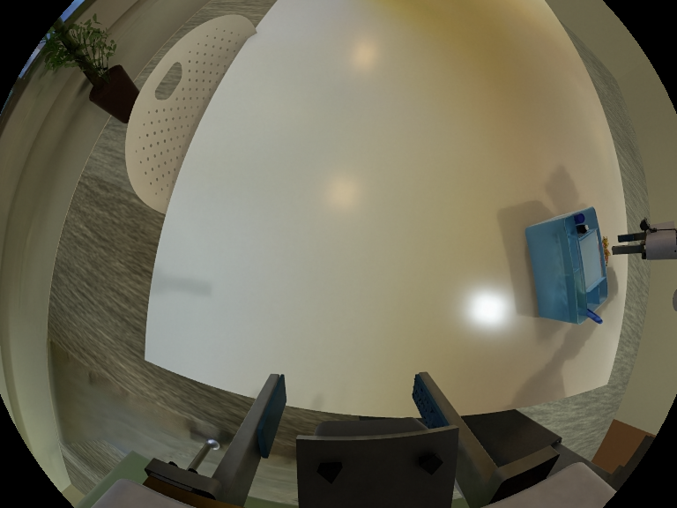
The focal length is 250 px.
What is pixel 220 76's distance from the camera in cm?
40.8

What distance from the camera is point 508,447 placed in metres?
0.31

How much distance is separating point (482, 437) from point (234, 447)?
56.2 centimetres

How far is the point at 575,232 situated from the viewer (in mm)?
309

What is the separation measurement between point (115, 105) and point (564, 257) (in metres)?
1.96

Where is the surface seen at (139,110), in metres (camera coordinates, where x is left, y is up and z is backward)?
(0.315, 0.227, -0.266)

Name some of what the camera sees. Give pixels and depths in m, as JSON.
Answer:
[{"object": "chair", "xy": [137, 174], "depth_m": 0.290}, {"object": "blue desk organizer", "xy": [574, 291], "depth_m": 0.296}, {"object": "potted plant", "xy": [110, 98], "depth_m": 0.791}]

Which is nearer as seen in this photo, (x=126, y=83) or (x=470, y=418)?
(x=470, y=418)

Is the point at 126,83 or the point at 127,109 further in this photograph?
the point at 127,109

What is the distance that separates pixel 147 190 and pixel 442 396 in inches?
17.83

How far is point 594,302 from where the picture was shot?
12.40 inches

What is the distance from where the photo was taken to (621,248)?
324 mm

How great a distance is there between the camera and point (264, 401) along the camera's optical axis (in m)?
0.11

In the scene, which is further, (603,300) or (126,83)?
(126,83)

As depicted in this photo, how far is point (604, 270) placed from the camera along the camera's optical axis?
0.31 metres

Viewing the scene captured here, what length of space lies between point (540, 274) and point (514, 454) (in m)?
0.36

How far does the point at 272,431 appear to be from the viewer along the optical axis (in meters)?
0.10

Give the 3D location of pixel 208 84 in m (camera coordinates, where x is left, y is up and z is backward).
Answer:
(0.270, 0.353, -0.393)
